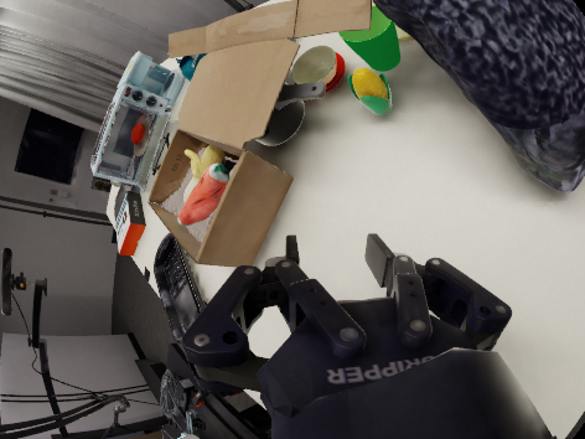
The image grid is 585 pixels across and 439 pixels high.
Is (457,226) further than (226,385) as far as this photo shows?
Yes

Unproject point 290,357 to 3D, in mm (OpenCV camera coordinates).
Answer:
(0, 44, 71)

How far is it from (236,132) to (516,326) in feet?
1.328

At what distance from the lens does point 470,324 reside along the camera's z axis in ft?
0.266

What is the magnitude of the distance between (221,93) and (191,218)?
204mm

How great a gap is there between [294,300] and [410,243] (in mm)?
210

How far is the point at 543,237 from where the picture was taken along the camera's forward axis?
16.7 centimetres

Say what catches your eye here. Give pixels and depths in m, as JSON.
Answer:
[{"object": "brown cardboard box", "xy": [237, 81], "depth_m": 0.311}, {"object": "light blue toy oven", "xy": [140, 96], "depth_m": 0.623}, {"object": "small bowl", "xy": [314, 62], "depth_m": 0.362}]

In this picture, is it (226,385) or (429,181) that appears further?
(429,181)

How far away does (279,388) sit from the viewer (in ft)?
0.198

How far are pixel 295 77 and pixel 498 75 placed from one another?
31.6 centimetres

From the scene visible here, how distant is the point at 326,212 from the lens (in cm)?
33.4

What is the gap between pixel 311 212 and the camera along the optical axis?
13.70 inches

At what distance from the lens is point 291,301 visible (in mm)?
104

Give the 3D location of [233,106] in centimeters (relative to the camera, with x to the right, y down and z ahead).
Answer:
(-8.0, -15.5, 31.0)

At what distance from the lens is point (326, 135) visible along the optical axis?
351mm

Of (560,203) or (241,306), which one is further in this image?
(560,203)

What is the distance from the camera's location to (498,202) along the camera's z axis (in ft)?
0.671
